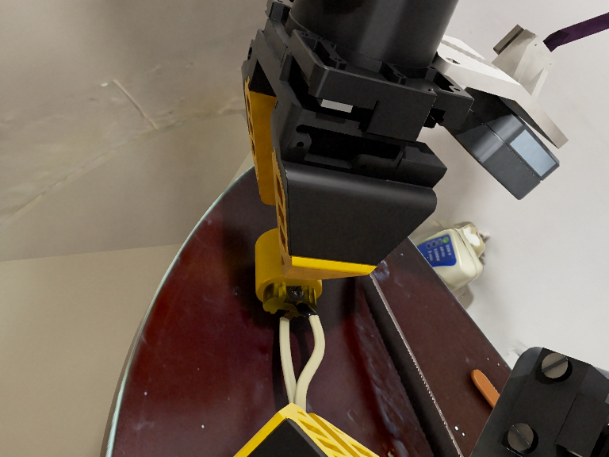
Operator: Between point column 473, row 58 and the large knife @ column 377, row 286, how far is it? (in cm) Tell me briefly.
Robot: It's about 13.1 cm.
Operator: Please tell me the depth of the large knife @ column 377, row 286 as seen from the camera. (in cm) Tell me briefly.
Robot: I'd estimate 30.4 cm.
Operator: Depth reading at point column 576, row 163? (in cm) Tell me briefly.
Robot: 49.4 cm.
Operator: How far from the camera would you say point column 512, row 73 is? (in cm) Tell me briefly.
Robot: Point column 512, row 73 sits about 24.5 cm away.
